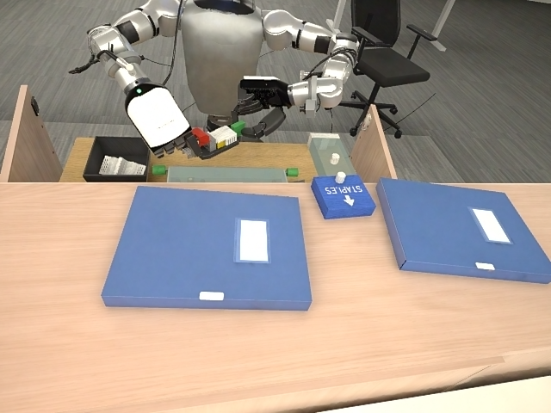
Operator: What distance is there between the blue folder at (473, 215) and pixel (407, 237) (centimetres)? Leave out the unit.
Robot: 19.5
Operator: In this image, which is closer: pixel (28, 175) or pixel (299, 283)?
Robot: pixel (299, 283)
Operator: If I'm looking through this camera, how far away is pixel (372, 333) (centimetres)? Leave out the unit.
Robot: 54.1
Operator: So which is further, pixel (246, 298) or the blue folder at (473, 215)?
Robot: blue folder at (473, 215)
Operator: what is distance of pixel (66, 296) to the camera
(in centimetres) Leave out the unit.
Robot: 50.6
